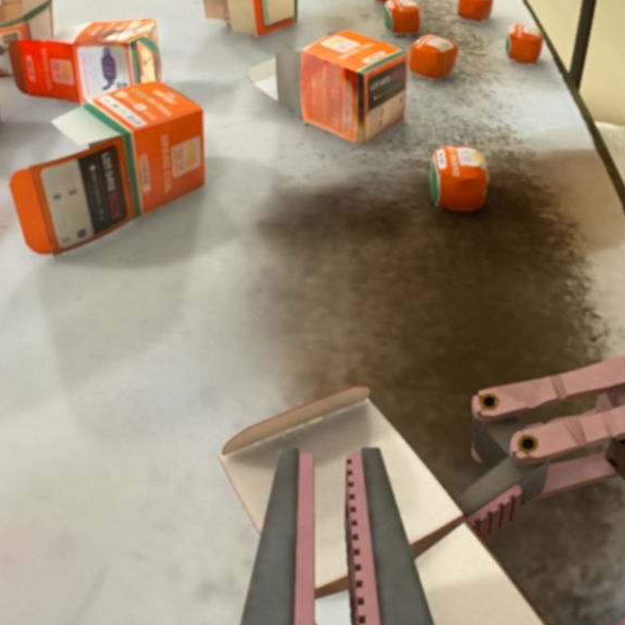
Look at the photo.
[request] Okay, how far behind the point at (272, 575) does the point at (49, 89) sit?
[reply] 339 mm
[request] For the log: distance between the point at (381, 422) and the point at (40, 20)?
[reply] 444 mm
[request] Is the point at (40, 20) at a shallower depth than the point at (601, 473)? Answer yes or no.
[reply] no
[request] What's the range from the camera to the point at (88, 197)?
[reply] 320 mm
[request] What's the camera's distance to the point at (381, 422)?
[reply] 198 mm
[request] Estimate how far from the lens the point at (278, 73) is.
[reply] 420 mm
